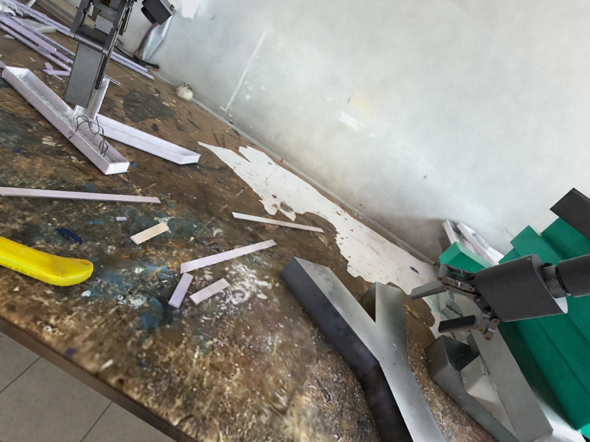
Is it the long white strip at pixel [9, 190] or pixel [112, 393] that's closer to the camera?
pixel [112, 393]
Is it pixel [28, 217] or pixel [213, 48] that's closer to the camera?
pixel [28, 217]
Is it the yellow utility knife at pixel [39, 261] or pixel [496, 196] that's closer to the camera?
yellow utility knife at pixel [39, 261]
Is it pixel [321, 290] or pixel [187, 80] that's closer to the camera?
pixel [321, 290]
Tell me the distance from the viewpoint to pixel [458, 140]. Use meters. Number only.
1.061
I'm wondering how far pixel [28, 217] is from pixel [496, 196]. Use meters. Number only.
1.138
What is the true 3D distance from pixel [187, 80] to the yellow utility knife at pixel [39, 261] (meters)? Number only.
0.873
